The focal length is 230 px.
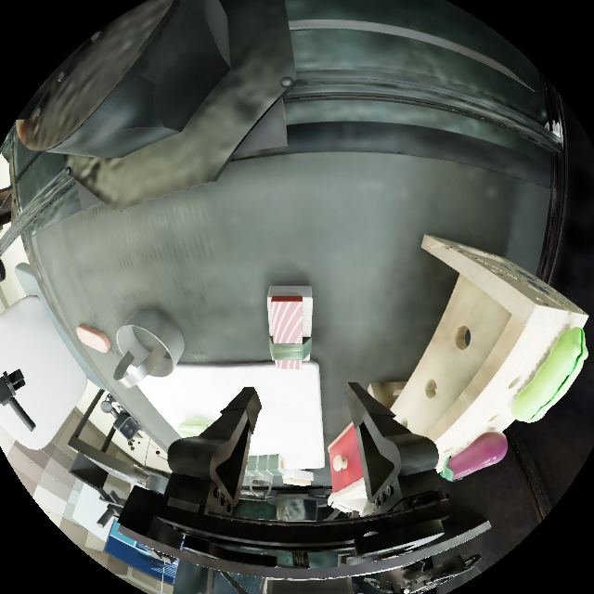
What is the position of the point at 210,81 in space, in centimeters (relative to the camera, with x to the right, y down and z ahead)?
(-5.0, -12.5, 8.3)

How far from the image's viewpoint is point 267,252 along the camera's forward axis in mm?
189

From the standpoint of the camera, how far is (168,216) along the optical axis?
0.558ft

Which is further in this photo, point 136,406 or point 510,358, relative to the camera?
point 136,406

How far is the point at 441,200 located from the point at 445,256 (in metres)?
0.059

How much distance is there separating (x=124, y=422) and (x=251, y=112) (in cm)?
53.7

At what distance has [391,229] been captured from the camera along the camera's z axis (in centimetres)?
17.7

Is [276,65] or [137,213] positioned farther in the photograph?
[137,213]

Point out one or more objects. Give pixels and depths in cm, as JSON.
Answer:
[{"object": "green pea pod", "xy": [522, 410], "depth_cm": 9.1}, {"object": "metal biscuit cutter", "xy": [139, 355], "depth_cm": 23.4}, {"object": "purple eggplant", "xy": [479, 458], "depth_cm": 11.6}, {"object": "pinkish brown block", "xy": [96, 342], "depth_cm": 23.2}]

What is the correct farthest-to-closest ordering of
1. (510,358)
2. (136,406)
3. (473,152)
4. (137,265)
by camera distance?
(136,406) > (137,265) > (473,152) > (510,358)

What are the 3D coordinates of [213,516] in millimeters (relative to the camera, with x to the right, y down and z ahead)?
(-32, 85, 55)

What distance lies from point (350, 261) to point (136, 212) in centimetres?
20.1

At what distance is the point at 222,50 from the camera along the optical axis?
68 mm

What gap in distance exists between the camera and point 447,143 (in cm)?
13.6

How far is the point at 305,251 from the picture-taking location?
188 millimetres

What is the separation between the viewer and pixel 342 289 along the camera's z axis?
0.205 meters

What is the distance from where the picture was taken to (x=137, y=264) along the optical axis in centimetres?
19.1

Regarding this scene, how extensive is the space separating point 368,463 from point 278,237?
173mm
